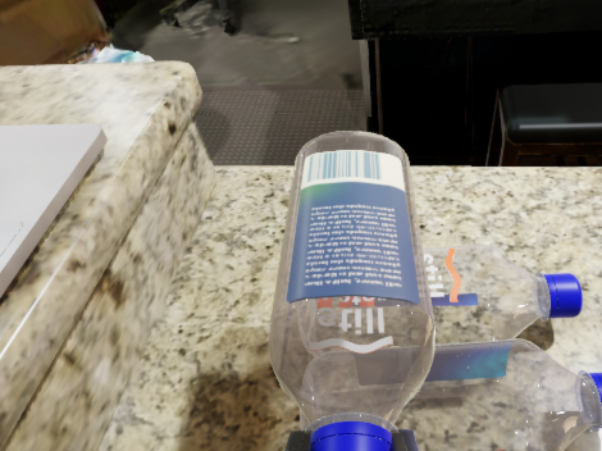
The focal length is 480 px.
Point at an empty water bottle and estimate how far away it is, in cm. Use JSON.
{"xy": [359, 235], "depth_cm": 19.2}
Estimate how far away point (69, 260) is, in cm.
26.5
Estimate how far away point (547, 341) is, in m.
0.327
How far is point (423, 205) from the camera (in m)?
0.425
